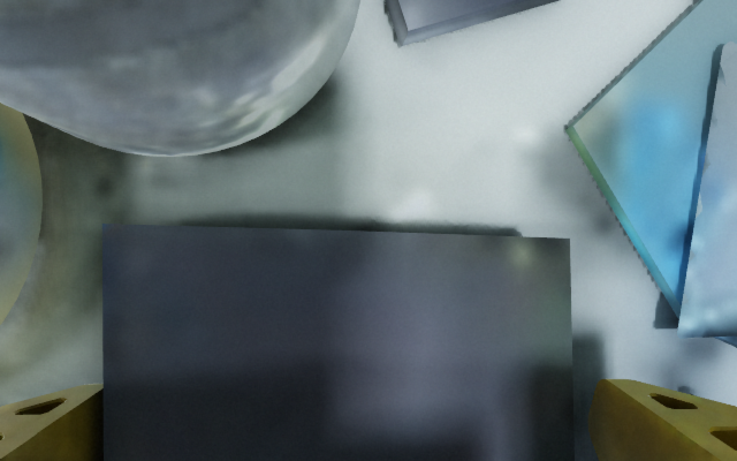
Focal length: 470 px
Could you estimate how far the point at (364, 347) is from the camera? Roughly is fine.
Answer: 9 centimetres
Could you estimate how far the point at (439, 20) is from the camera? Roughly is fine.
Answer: 11 centimetres
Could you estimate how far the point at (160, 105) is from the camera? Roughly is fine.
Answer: 7 centimetres
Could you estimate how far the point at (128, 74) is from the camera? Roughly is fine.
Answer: 5 centimetres
